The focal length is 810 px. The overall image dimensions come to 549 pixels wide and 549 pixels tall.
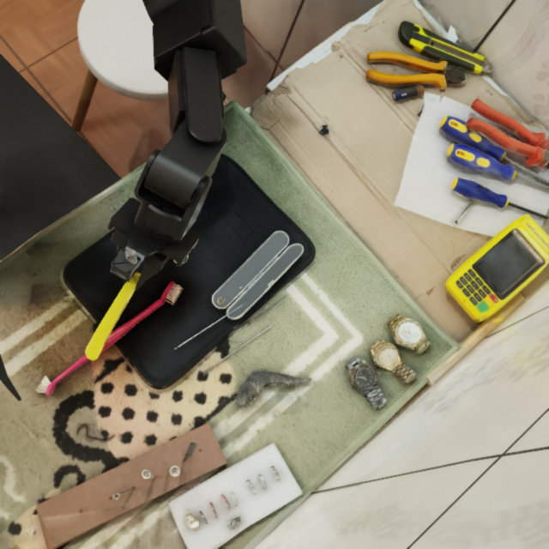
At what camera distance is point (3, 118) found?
1798 millimetres

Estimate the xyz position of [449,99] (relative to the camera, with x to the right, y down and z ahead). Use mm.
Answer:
(276, -277, 1275)

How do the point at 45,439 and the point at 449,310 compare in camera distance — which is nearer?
the point at 45,439

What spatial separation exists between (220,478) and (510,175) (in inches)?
24.74

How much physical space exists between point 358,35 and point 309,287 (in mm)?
424

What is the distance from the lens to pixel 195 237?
102.5 centimetres

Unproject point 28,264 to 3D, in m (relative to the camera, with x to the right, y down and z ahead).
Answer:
(-0.338, -0.014, 1.108)

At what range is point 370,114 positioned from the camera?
1.25 m

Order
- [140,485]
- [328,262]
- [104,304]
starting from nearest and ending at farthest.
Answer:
1. [140,485]
2. [104,304]
3. [328,262]

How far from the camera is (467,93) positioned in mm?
1289

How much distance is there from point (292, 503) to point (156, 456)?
189 millimetres

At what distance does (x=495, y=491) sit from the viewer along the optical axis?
1.688 ft

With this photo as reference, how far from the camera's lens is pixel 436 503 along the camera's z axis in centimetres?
59.2

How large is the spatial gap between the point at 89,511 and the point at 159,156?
453 millimetres

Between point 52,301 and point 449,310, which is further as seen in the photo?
point 449,310

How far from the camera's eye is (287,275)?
3.799 ft

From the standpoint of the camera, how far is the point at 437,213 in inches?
47.97
